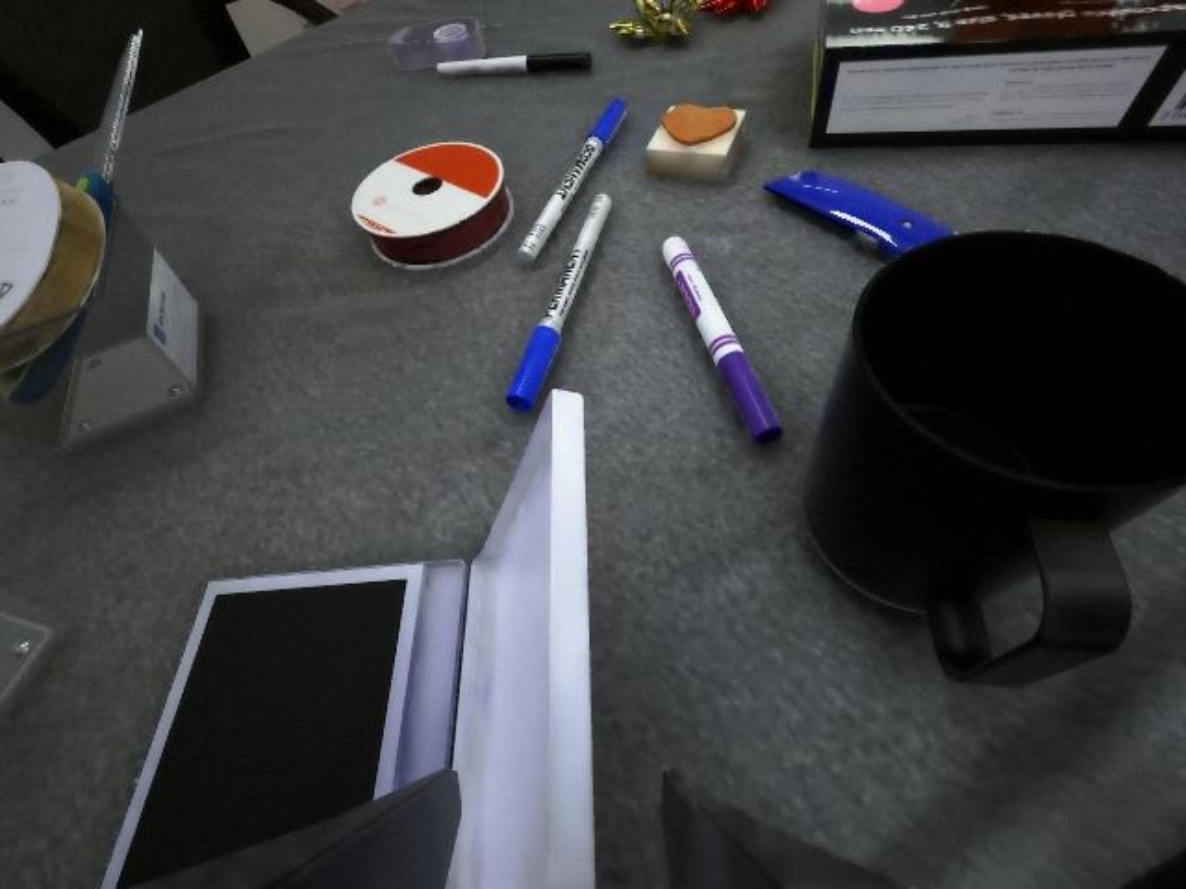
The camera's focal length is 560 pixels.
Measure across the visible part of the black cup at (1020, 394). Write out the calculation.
Actual size ~ 12.6 cm
Edges: (939, 661), (1070, 235)
Size in pixels = sqrt((1070 - 939)**2 + (661 - 235)**2) = 446 px
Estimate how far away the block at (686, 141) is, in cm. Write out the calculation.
Actual size ~ 5.7 cm
Edges: (652, 138), (739, 146)
Size in pixels = sqrt((739 - 652)**2 + (146 - 138)**2) = 87 px
Depth = focal length * actual size / size in pixels = 560 * 5.7 / 87 = 36.7 cm
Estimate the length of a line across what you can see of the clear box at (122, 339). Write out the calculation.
Actual size ~ 11.5 cm
Edges: (38, 446), (175, 274)
Size in pixels = sqrt((175 - 38)**2 + (446 - 274)**2) = 220 px
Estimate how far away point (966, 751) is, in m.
0.18
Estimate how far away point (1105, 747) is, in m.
0.17
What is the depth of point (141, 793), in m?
0.20
